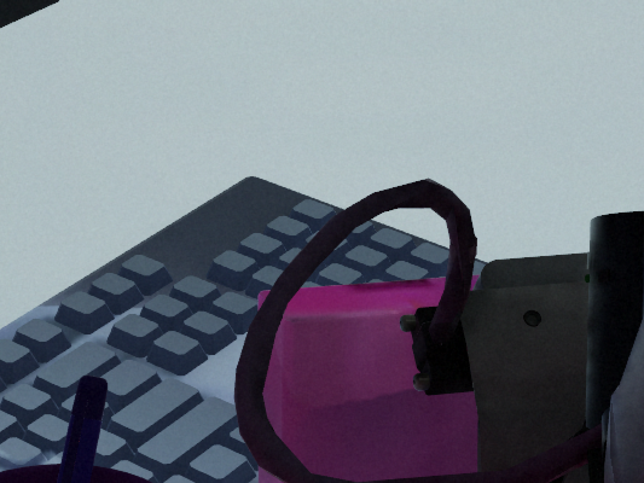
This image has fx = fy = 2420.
From where the picture was taken, the point at [430, 332] is about 65 cm away.
The depth of the point at [225, 205] minus the depth of the point at [296, 263] comes out to 49 cm.
The dark violet pen at pixel [80, 470] has a depth from the camera of 69 cm.
Depth-wise, of the point at [344, 348] and the point at [332, 230], the nearer is the point at [332, 230].
The point at [129, 348] is at a depth of 93 cm.
The z-distance from the camera to the point at [221, 415] is 88 cm.
